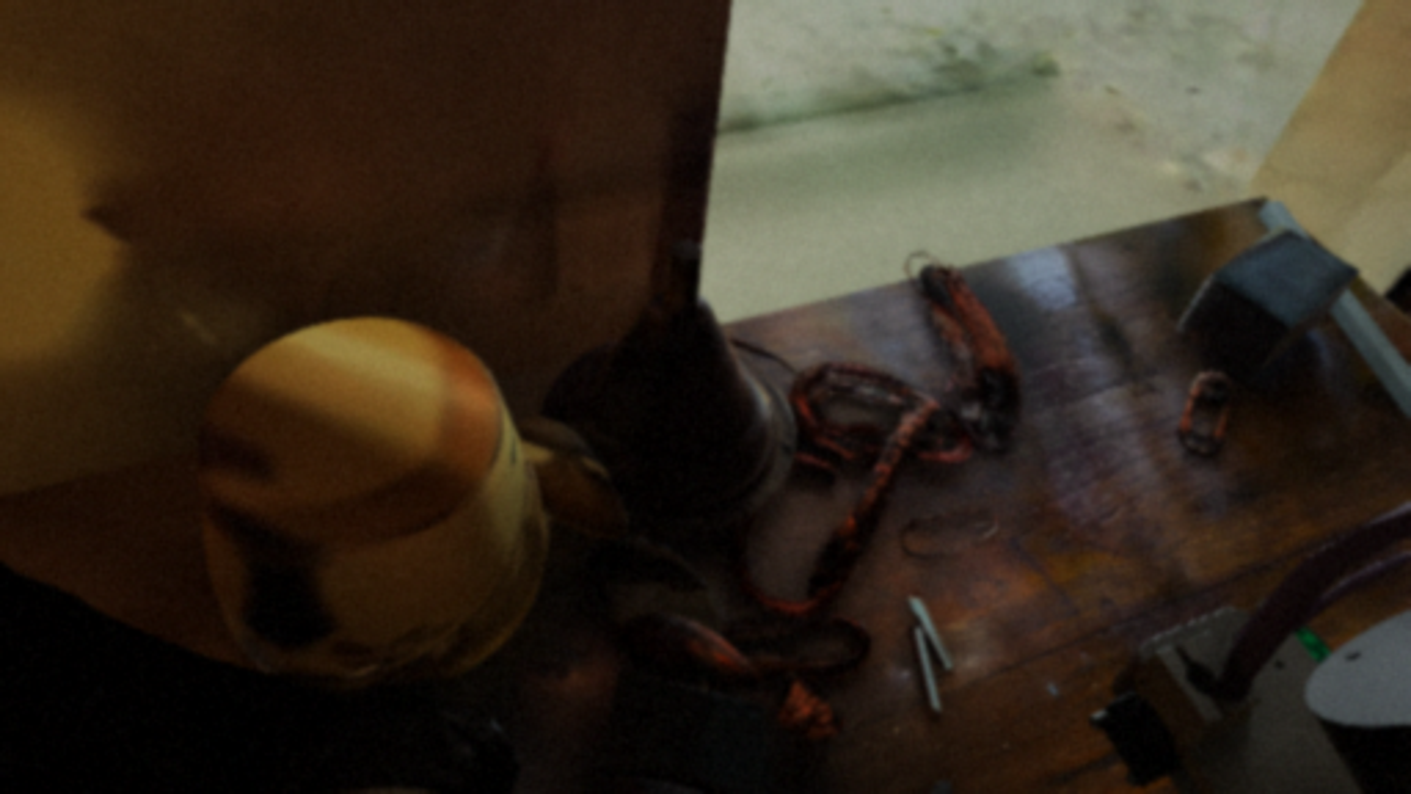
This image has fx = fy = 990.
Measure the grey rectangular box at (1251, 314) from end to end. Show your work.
Physical span ≈ 14.9 cm
Endpoints: (1217, 358), (1311, 240)
Span in pixels = sqrt((1311 - 1217)^2 + (358 - 240)^2) = 151 px
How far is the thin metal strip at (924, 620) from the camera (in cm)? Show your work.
Physical span ≈ 6.0 cm
Endpoints: (910, 592), (948, 666)
Span in pixels = sqrt((948 - 910)^2 + (666 - 592)^2) = 83 px
Distance = focal length * physical span / span in pixels = 990 * 6.0 / 83 = 71.6 cm
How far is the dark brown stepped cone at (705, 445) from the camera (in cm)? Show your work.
Physical span ≈ 16.6 cm
Endpoints: (622, 334), (755, 512)
Span in pixels = sqrt((755 - 622)^2 + (512 - 334)^2) = 222 px
Distance = focal length * physical span / span in pixels = 990 * 16.6 / 222 = 74.0 cm
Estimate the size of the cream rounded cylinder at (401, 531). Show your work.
Physical span ≈ 23.8 cm
Endpoints: (248, 361), (501, 643)
Span in pixels = sqrt((501 - 248)^2 + (643 - 361)^2) = 379 px
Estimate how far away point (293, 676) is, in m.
0.619
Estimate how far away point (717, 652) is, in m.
0.633
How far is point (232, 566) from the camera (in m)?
0.573
